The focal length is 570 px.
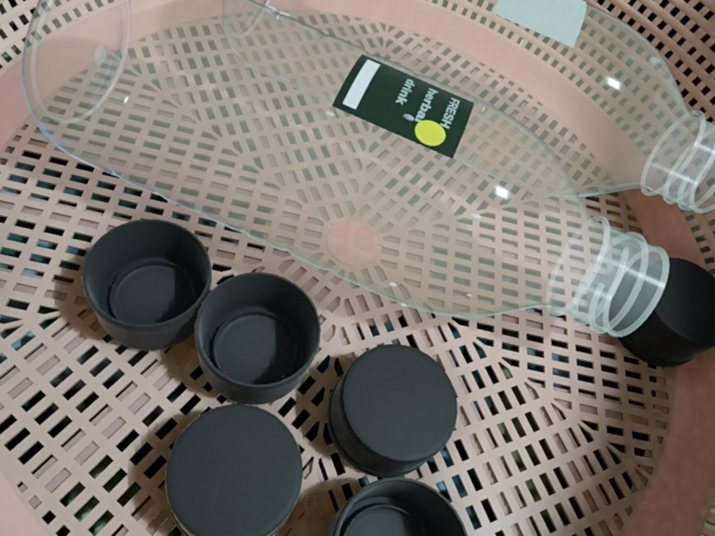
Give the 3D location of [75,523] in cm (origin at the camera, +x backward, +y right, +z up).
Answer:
(-13.7, -6.9, -6.2)

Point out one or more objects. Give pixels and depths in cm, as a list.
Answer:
- black cap (132, 288): 16.7 cm
- clear bottle (277, 125): 13.8 cm

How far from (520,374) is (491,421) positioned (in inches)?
0.77

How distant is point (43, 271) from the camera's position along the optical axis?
0.165 meters

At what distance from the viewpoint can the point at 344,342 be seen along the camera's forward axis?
0.582 ft

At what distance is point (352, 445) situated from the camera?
0.485 ft

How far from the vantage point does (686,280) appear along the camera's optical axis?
0.627 ft

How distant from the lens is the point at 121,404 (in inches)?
6.00

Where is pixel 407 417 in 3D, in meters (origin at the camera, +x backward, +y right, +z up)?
(-0.148, 0.013, -0.039)

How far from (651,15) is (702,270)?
26.9cm

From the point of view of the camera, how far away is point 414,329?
18.3 cm

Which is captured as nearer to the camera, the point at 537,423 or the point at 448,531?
the point at 448,531

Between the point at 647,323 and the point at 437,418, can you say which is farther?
the point at 647,323

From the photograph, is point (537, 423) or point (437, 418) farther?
point (537, 423)

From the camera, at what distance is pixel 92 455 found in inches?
5.71

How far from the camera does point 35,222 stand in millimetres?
172

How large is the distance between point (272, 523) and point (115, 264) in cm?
8.7

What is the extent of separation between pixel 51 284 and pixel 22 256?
0.013 metres
